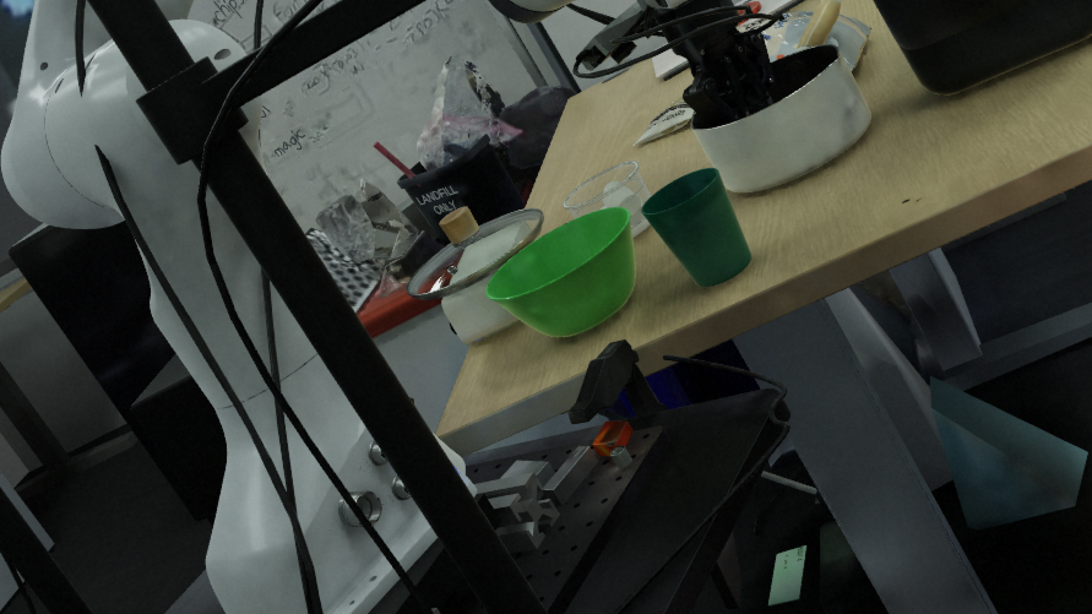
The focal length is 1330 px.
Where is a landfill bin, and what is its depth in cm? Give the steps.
Location: (474, 179)
Edge pixels: (407, 193), (498, 123)
Size in the image = √((498 − 407)² + (193 − 123)²) = 115 px
Physical size ≈ 21.6 cm
Depth = focal length × physical size ÷ size in the image = 1330 × 21.6 ÷ 115 = 249.8 cm
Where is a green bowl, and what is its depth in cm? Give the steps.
Location: (558, 294)
Edge pixels: (508, 311), (633, 248)
Size in the image = √((633 − 508)² + (311 − 248)²) = 140 px
Physical size ≈ 12.9 cm
Depth = focal length × physical size ÷ size in the image = 1330 × 12.9 ÷ 140 = 122.5 cm
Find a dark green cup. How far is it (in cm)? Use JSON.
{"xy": [675, 210], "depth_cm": 112.7}
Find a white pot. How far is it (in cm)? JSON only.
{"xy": [819, 129], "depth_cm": 126.4}
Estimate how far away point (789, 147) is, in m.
1.268
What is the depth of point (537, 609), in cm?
75.2
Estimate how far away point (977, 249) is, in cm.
266.8
